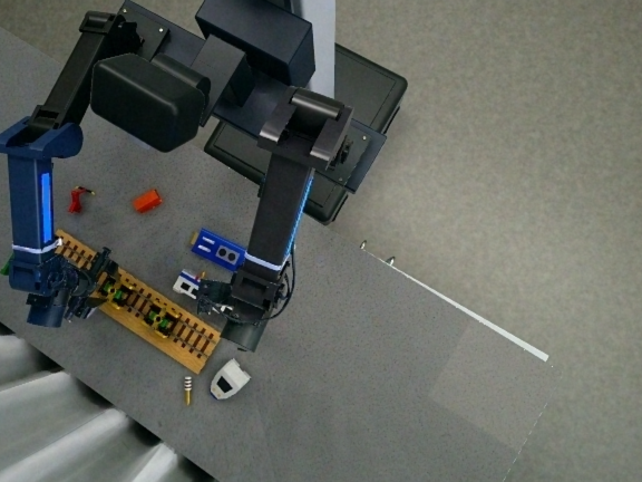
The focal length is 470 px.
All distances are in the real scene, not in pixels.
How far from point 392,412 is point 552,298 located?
108.6 centimetres

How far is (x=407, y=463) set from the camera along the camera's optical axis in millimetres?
1043

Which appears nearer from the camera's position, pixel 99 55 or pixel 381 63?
pixel 99 55

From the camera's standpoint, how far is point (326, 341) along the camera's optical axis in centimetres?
107.2

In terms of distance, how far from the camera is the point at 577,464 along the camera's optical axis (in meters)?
1.80

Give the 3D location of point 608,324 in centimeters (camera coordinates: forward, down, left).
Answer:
(184.6, 30.8, -106.0)

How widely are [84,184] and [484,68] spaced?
1.59 metres

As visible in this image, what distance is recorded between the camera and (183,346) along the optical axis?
3.507 ft

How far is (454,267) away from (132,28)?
141.0 centimetres

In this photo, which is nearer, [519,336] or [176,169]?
[176,169]

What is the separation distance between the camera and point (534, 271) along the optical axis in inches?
73.63

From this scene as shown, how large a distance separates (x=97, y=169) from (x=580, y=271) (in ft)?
5.64

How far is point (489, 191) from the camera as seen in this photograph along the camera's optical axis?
1.90 metres

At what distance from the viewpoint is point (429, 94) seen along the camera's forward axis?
1948 mm

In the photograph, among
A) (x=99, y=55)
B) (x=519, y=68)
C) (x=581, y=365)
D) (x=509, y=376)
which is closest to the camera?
(x=99, y=55)

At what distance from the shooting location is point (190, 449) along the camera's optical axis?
1.05 m

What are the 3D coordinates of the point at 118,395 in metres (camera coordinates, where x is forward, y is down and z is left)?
(1.069, 0.361, 0.473)
